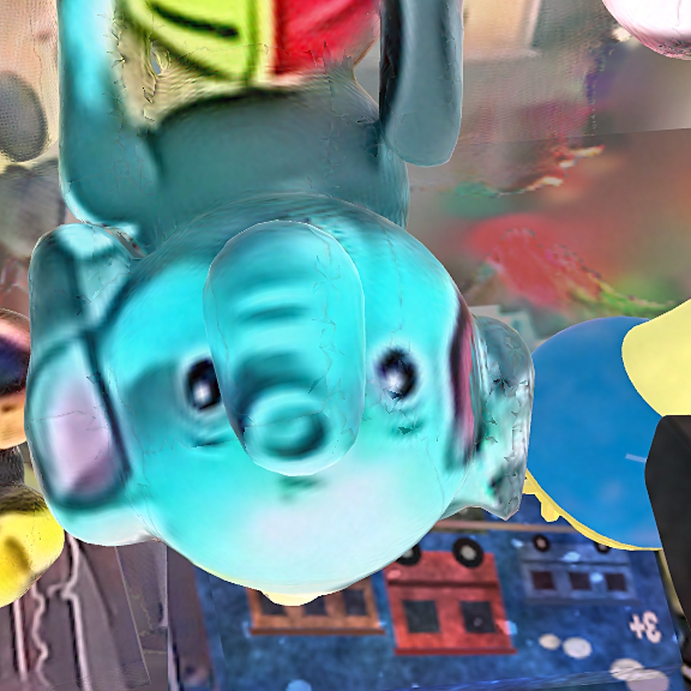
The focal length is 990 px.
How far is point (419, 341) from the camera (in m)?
0.117
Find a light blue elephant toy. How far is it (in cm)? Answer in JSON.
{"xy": [277, 385], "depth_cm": 9.1}
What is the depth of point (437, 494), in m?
0.123
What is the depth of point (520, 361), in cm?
13.5
